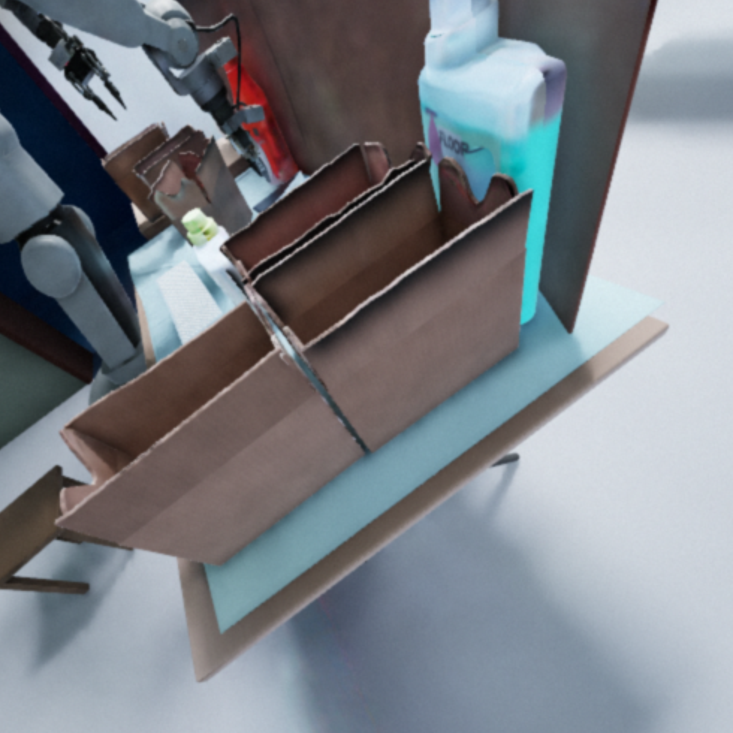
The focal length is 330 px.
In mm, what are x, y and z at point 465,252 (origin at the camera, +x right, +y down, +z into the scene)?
(72, -84, 264)

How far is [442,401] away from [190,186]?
25.36 inches

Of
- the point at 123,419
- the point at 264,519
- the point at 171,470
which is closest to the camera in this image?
the point at 171,470

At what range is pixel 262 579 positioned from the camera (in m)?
0.33

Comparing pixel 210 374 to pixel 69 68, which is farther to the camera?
pixel 69 68

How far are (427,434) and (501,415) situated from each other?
7.9 centimetres

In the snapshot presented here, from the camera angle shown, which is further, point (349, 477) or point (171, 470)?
point (349, 477)

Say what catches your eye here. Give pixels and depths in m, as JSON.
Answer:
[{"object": "brown cardboard carton", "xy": [298, 204], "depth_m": 0.404}, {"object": "brown cardboard box", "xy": [395, 313], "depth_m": 0.261}]

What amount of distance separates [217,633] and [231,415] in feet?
0.83

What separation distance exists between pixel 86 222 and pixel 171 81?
0.55m

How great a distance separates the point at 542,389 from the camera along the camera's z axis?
372 millimetres

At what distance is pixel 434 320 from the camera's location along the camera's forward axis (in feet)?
0.96

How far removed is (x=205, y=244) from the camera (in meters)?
0.50

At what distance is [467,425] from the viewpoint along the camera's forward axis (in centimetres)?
37.0

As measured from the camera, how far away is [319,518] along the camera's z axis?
35.1 cm

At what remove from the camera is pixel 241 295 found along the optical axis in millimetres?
495

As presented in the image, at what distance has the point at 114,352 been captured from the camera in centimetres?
100.0

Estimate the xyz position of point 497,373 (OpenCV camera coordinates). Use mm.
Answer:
(144, 11, 398)
